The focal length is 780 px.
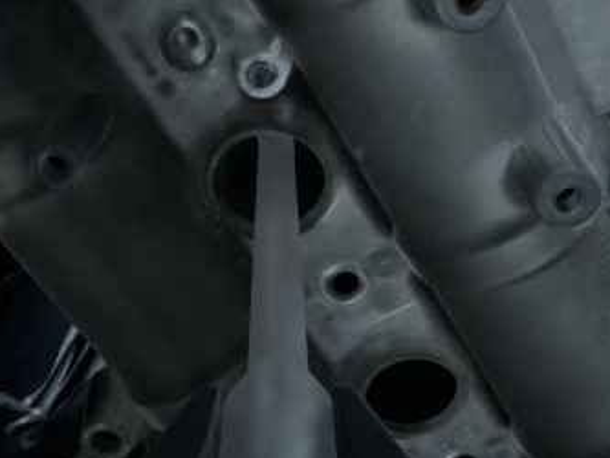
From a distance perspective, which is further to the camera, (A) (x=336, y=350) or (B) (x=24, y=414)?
(B) (x=24, y=414)

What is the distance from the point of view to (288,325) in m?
0.133

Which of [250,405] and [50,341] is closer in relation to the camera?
[250,405]

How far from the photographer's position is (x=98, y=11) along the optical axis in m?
0.186

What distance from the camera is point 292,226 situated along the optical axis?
0.168 metres

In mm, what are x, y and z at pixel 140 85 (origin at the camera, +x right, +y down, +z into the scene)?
(-42, -36, 195)

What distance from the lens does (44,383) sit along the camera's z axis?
847mm

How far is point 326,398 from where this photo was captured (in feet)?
0.382

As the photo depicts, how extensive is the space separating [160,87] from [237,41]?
23 millimetres

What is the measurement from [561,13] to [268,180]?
0.082 metres

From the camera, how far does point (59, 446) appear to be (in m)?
0.852

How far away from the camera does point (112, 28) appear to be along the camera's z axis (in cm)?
18.8

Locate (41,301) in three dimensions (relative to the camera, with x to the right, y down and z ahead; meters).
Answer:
(-0.305, 0.084, 0.891)

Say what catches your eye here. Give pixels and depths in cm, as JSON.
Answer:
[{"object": "silver metal pipes", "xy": [43, 405], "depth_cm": 84.4}]

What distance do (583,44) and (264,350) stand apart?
0.396ft

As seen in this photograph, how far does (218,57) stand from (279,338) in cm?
9.0

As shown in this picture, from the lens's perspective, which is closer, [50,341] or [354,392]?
[354,392]

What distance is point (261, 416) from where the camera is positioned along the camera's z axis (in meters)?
0.107
